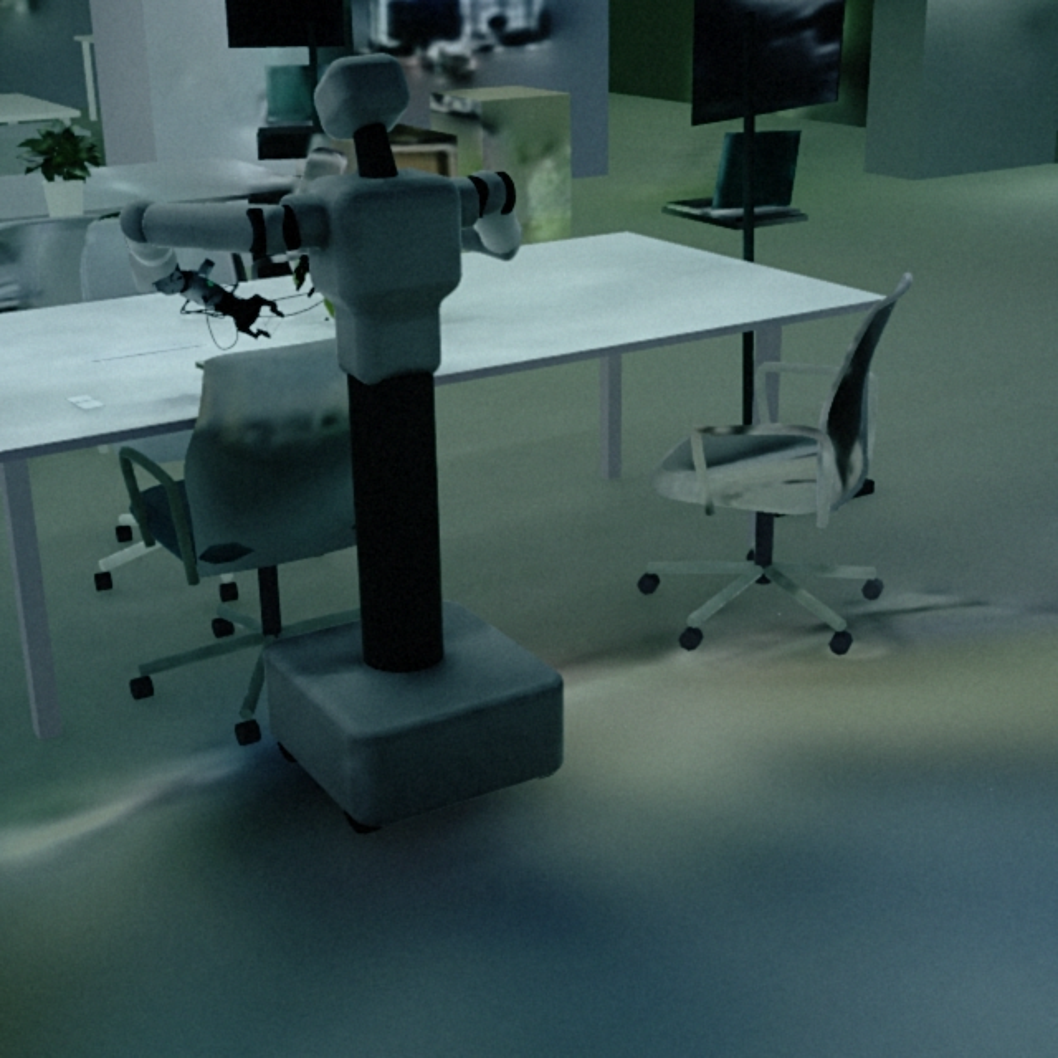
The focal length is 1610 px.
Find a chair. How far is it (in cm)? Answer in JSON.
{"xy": [726, 465], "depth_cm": 398.8}
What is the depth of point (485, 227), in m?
3.21
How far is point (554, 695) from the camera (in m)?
3.23
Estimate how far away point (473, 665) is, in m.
3.31
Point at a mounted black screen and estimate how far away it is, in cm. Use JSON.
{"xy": [741, 61], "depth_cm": 476.9}
